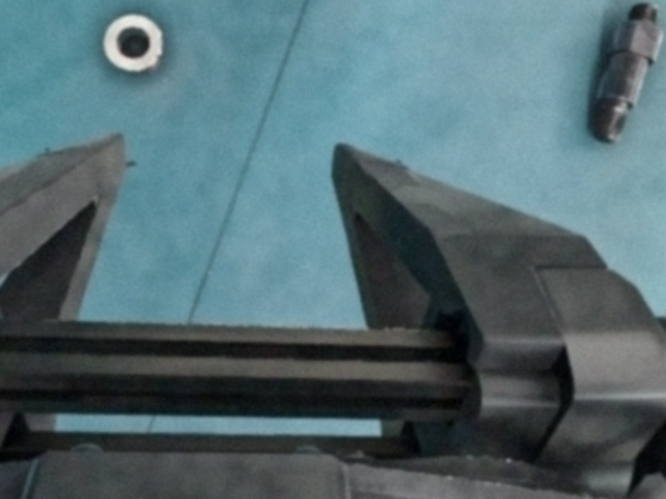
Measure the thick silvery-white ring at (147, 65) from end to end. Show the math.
Physical size ~ 2.7 cm
Edge pixels: (112, 24), (157, 68)
Size in pixels = sqrt((157 - 112)**2 + (68 - 24)**2) = 63 px
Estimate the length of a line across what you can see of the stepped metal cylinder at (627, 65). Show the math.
Physical size ~ 6.8 cm
Edge pixels: (602, 141), (648, 3)
Size in pixels = sqrt((648 - 602)**2 + (141 - 3)**2) = 145 px
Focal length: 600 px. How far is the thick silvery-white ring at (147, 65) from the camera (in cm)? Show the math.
Depth = focal length * physical size / size in pixels = 600 * 2.7 / 63 = 25.7 cm
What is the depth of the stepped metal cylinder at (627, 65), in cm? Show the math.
Depth = focal length * physical size / size in pixels = 600 * 6.8 / 145 = 28.1 cm
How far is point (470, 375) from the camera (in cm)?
8.5
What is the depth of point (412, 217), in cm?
10.4
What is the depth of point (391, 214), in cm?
11.5
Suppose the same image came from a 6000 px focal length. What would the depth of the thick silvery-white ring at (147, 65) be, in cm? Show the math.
Depth = focal length * physical size / size in pixels = 6000 * 2.7 / 63 = 257.1 cm
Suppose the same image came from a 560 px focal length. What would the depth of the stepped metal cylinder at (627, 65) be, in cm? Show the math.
Depth = focal length * physical size / size in pixels = 560 * 6.8 / 145 = 26.3 cm
